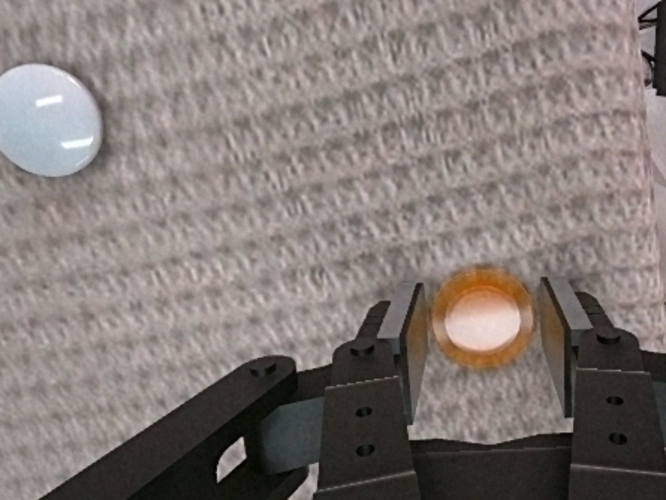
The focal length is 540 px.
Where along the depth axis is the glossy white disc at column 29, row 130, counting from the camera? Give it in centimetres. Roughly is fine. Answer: 16 centimeters.
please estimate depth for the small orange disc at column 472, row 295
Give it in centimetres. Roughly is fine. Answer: 15 centimeters.
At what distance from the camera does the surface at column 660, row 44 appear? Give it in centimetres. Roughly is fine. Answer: 68 centimeters.
